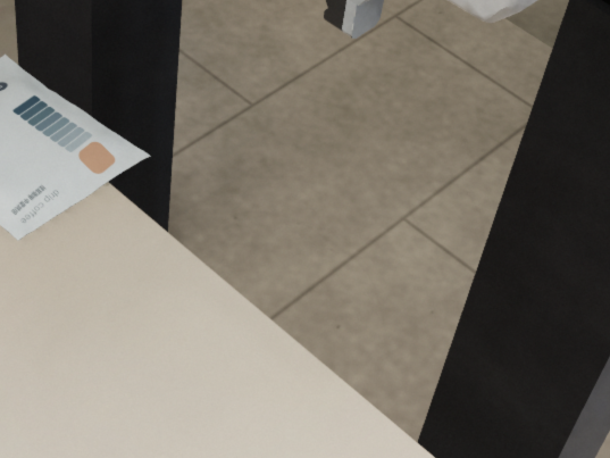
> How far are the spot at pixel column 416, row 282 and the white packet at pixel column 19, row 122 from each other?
~1180 millimeters
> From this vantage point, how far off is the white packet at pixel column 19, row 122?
~754 millimeters
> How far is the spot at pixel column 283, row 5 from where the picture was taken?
~2266 millimeters
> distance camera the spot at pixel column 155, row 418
~639 millimeters
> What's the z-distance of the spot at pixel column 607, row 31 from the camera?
~925 millimeters
